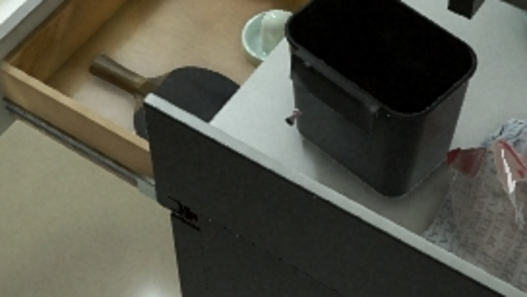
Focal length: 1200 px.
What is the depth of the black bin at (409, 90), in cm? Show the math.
True span ≈ 22.1 cm
Opposite edges: (284, 26), (453, 138)
Apparent span = √((453 − 284)² + (138 − 26)²) = 203 px
Distance = focal length × true span / apparent span = 1200 × 22.1 / 203 = 130.6 cm
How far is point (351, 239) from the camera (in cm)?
116.4
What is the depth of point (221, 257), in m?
1.362
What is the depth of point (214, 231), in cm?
133.1
